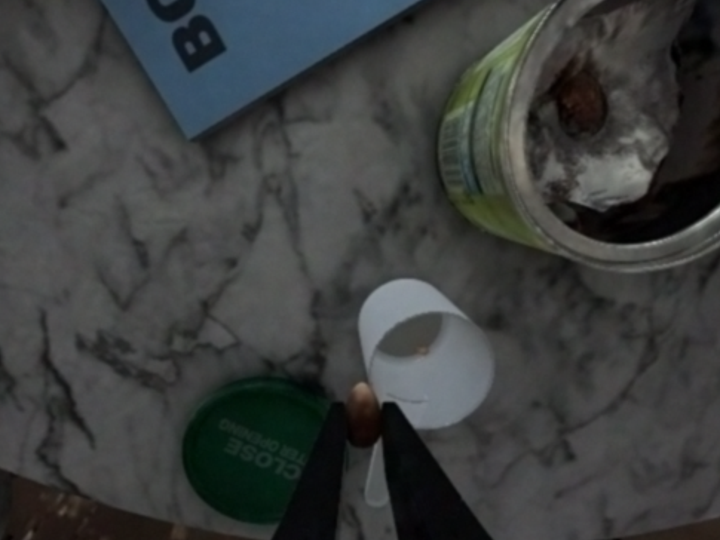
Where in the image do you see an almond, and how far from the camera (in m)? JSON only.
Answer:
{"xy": [368, 430], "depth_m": 0.110}

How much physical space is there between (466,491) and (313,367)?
0.115m

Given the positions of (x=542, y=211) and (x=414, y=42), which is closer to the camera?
(x=542, y=211)

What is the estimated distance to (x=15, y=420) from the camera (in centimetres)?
17.2

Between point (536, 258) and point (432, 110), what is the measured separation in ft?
0.278

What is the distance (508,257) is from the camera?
176 millimetres

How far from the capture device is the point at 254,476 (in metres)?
0.187

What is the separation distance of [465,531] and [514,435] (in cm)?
14.5

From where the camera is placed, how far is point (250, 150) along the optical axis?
15.2cm

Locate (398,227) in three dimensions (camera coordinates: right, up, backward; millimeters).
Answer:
(17, 20, -167)

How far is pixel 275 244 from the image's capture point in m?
0.163

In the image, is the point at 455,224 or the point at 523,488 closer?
the point at 455,224

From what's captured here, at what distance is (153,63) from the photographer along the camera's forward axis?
0.434 feet

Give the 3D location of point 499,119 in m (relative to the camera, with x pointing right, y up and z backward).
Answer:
(0.038, 0.042, -0.103)

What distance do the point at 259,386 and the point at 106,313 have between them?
8.2cm

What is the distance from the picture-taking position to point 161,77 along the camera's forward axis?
0.440ft

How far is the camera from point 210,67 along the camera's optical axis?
0.136 meters

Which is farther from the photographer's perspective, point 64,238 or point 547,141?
point 64,238

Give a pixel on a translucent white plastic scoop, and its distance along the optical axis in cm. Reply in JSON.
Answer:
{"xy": [383, 331], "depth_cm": 12.8}
